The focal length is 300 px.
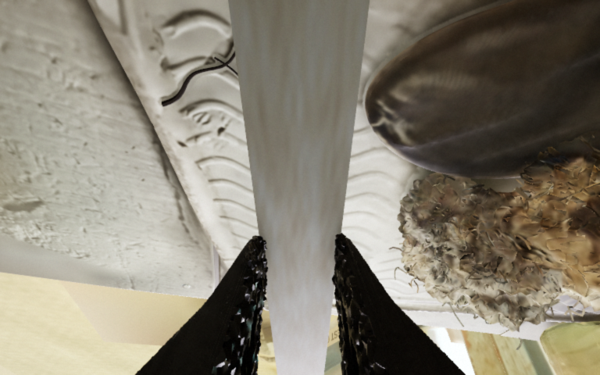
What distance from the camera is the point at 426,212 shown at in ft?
0.567

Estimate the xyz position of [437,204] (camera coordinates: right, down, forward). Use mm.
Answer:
(80, 10, 175)

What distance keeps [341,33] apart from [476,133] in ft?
0.395

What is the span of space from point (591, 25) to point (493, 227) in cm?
9.2

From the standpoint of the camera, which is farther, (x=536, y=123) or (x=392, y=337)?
(x=536, y=123)

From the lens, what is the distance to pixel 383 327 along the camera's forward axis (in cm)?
6.2

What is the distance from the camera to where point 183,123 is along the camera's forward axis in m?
0.167

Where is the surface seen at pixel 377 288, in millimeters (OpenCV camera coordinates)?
(19, 25, 74)

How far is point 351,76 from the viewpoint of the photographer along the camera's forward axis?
6.7 cm

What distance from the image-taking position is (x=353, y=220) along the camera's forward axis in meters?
0.226

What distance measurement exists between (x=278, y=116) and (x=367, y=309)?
0.160 feet

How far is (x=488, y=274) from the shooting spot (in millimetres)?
158

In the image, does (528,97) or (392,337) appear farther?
(528,97)

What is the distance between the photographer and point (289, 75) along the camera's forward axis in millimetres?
67

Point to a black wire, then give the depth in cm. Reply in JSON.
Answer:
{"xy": [180, 92], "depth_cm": 15.2}

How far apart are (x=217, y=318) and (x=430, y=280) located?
17.6 centimetres

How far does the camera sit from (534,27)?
0.121 metres

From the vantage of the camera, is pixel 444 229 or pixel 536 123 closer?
pixel 536 123
